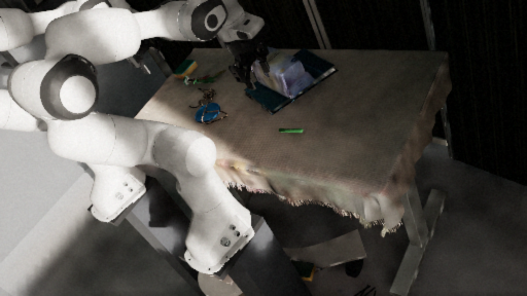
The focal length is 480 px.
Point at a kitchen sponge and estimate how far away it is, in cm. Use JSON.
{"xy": [182, 70], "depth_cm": 209.4}
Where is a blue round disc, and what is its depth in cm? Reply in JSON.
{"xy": [210, 116], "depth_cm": 180.6}
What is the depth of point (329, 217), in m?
2.23
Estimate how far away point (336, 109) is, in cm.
157.3
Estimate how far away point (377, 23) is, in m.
1.88
